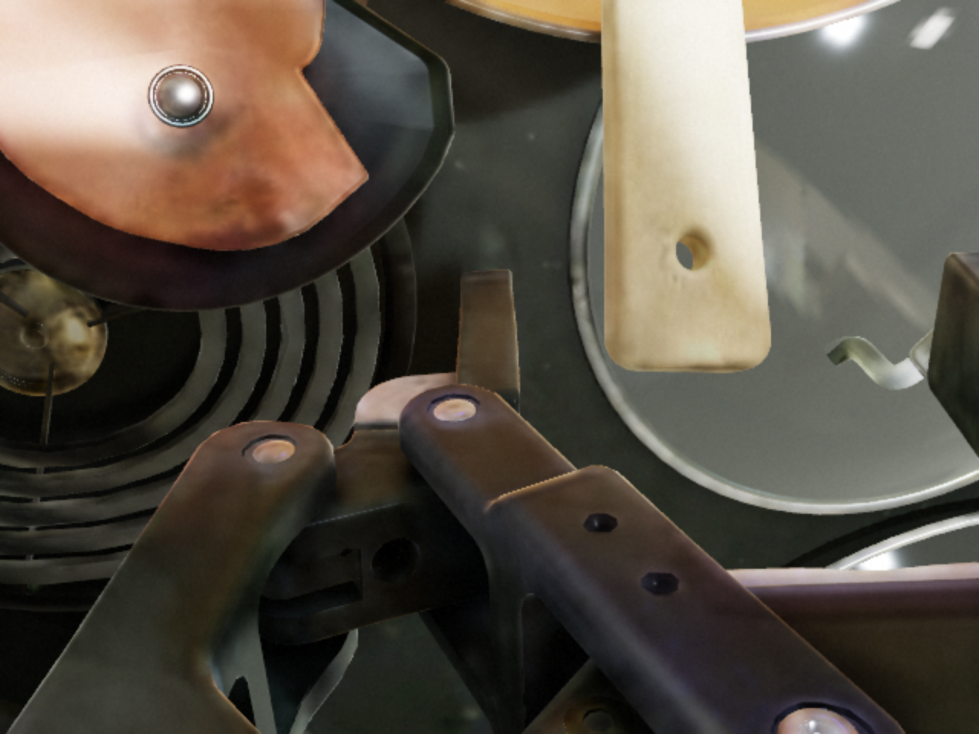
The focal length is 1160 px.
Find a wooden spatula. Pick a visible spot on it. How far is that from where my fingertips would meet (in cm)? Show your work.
Where the fingertips would meet: pixel (718, 309), depth ≈ 17.1 cm
Wooden spatula: pixel (649, 55), depth ≈ 18.9 cm
Forward = object depth − fingertip depth = 18.9 − 17.1 = 1.8 cm
Right of the fingertips ≈ -0.8 cm
Down from the fingertips ≈ -4.2 cm
Total distance = √(forward² + right² + down²) = √(1.8² + (-0.8)² + (-4.2)²) = 4.6 cm
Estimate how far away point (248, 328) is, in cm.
35.7
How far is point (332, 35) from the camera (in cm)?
17.8
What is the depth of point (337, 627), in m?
0.123
